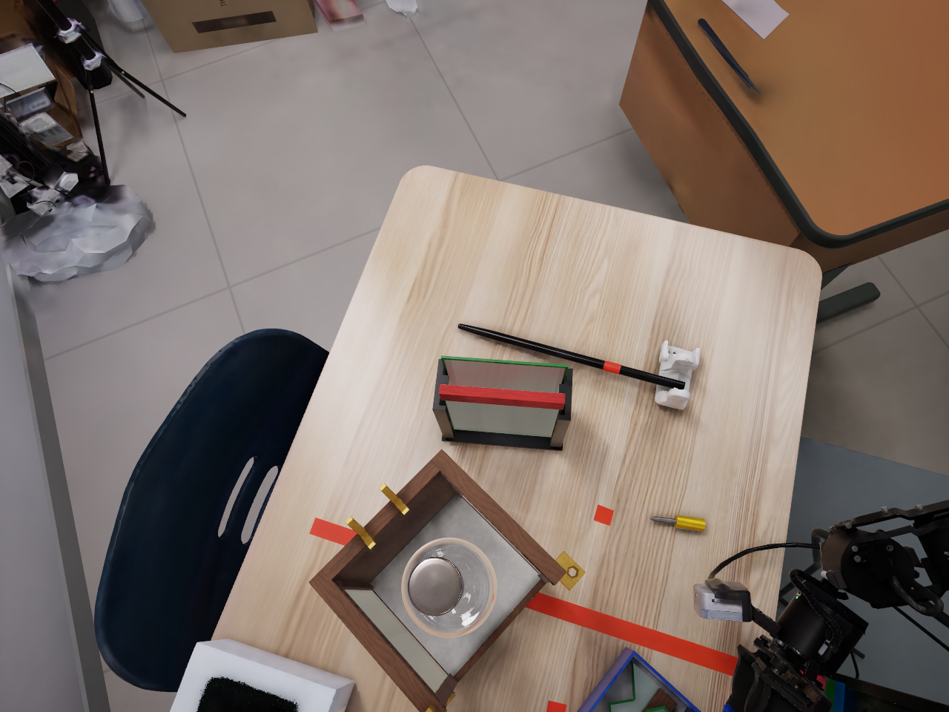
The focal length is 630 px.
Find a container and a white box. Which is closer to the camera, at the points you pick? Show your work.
Container: pixel (441, 584), depth ≈ 52.6 cm
White box: pixel (222, 660), depth ≈ 63.8 cm
Depths: 52.6 < 63.8
Closer: container
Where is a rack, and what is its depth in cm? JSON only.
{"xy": [500, 439], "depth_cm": 77.8}
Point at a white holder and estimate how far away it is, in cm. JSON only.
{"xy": [672, 360], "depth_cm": 77.9}
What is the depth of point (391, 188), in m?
1.79
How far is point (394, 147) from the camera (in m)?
1.84
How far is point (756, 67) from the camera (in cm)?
94.8
